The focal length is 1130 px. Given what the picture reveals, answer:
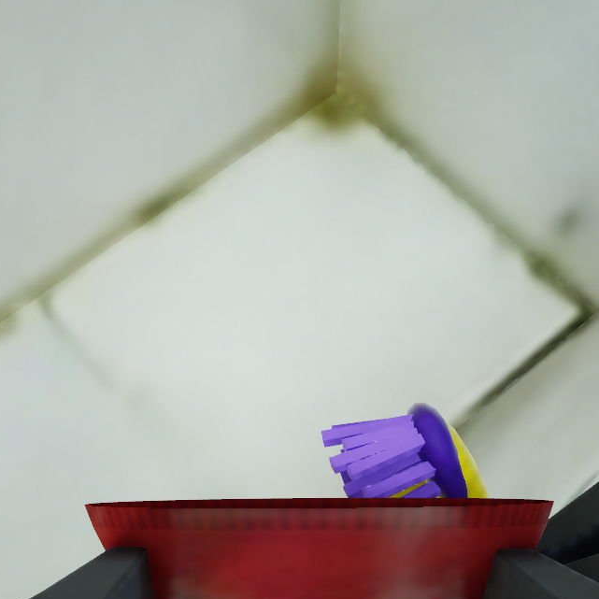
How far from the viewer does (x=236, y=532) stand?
0.122m

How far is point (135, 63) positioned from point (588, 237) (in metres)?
0.125

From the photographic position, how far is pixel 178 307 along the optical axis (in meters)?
0.319

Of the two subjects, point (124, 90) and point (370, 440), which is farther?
point (124, 90)

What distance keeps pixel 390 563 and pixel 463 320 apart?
196mm

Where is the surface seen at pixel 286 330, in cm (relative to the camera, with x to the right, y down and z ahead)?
(-0.4, 0.9, 31.6)

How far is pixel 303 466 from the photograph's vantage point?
0.296 meters

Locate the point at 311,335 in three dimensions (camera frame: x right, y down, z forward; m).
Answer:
(0.003, 0.010, 0.315)

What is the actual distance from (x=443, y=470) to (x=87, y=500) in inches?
6.78

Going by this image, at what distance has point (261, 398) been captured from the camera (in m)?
0.306

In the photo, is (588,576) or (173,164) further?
(173,164)

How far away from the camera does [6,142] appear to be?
10.46 inches

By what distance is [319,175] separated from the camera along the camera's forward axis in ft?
1.119

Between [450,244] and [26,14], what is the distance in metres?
0.141

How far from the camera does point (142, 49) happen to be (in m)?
0.277

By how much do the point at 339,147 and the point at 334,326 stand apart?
0.061 metres

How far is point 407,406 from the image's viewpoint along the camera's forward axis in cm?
30.5

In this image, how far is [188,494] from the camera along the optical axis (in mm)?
292

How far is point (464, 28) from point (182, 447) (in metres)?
0.129

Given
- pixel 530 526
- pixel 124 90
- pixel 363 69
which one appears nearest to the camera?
pixel 530 526

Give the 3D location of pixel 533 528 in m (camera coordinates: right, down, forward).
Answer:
(0.025, 0.025, 0.122)

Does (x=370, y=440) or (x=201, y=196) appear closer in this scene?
(x=370, y=440)

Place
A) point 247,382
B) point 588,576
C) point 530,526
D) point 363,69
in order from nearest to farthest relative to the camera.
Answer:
point 530,526
point 588,576
point 247,382
point 363,69
